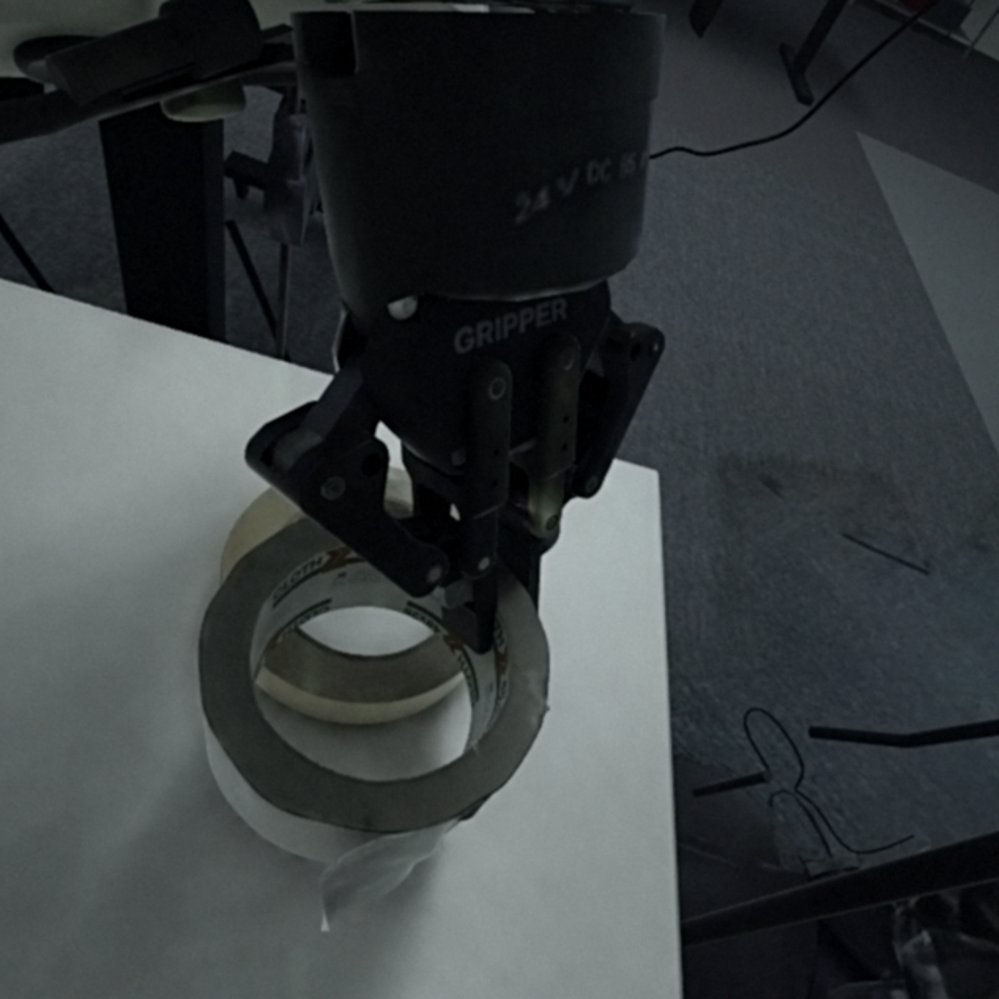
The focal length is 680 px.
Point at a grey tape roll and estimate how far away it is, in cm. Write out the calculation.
Location: (284, 596)
Edges: (222, 792), (516, 578)
Span in pixels = sqrt((516 - 222)^2 + (792 - 578)^2) = 364 px
Real span ≈ 10.5 cm
Depth = focal length * real span / span in pixels = 680 * 10.5 / 364 = 19.6 cm
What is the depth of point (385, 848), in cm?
17.4
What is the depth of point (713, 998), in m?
0.917
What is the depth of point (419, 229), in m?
0.131
